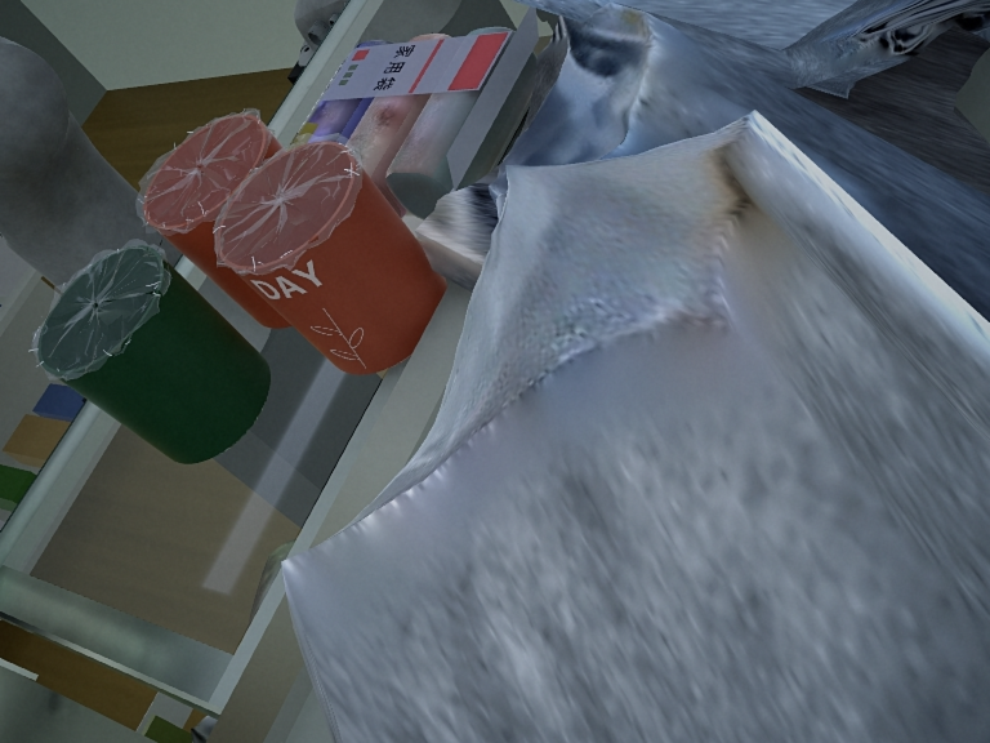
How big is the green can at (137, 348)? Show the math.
True span ≈ 11.5 cm
Edges: (71, 277), (229, 447)
Span in pixels = √((229 − 71)² + (447 − 277)²) = 232 px
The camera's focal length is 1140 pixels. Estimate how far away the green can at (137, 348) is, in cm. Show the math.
Depth = focal length × true span / span in pixels = 1140 × 11.5 / 232 = 56.5 cm
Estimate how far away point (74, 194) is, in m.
0.925
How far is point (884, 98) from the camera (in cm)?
43.5
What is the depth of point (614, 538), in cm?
27.9
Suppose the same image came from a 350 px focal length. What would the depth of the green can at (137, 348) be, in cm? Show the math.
Depth = focal length × true span / span in pixels = 350 × 11.5 / 232 = 17.3 cm
